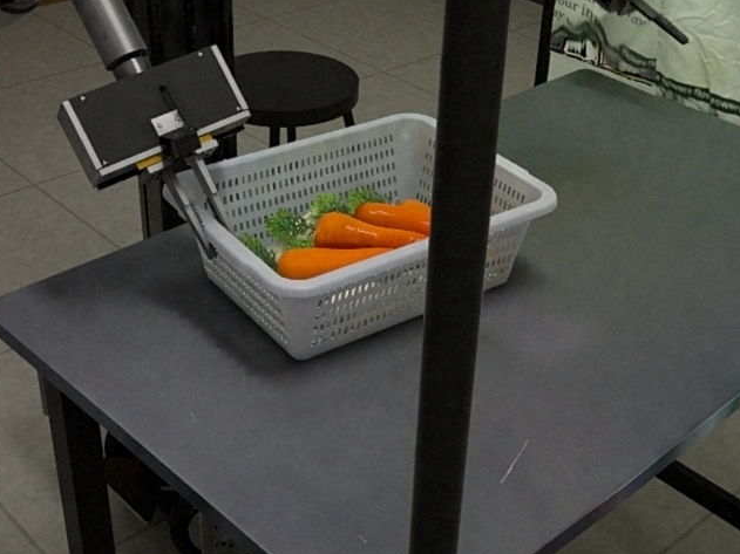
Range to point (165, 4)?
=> Its depth is about 1630 millimetres.
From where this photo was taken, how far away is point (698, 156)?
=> Looks like 1493 millimetres.
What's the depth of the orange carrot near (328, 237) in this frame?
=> I'd say 1146 millimetres.
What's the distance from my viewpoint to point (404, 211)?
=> Roughly 1192 millimetres.
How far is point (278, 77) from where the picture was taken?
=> Roughly 2390 millimetres from the viewpoint.
